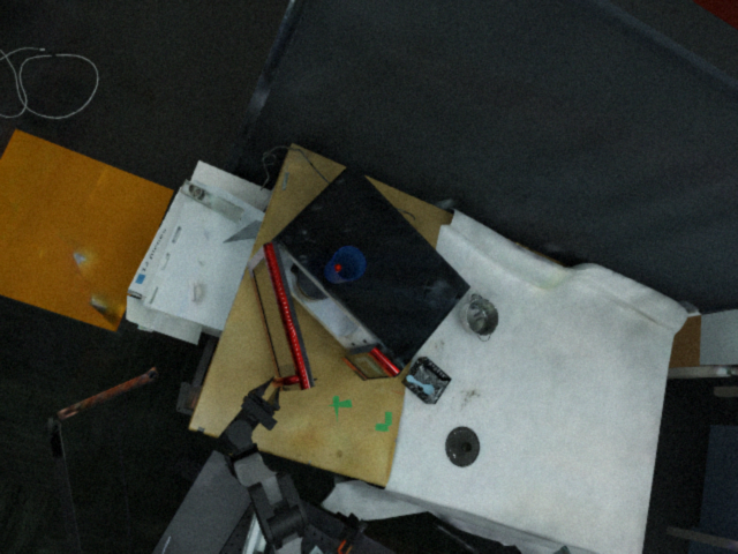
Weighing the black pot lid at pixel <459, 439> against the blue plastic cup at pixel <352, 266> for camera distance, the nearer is the blue plastic cup.
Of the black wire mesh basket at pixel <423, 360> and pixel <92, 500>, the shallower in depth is the black wire mesh basket at pixel <423, 360>.
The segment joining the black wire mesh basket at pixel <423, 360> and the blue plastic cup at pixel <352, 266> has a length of 1.6 ft.
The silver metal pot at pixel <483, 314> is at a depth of 6.9 ft.
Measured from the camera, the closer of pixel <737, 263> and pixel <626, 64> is pixel <626, 64>.
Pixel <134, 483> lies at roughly 7.5 ft from the camera.
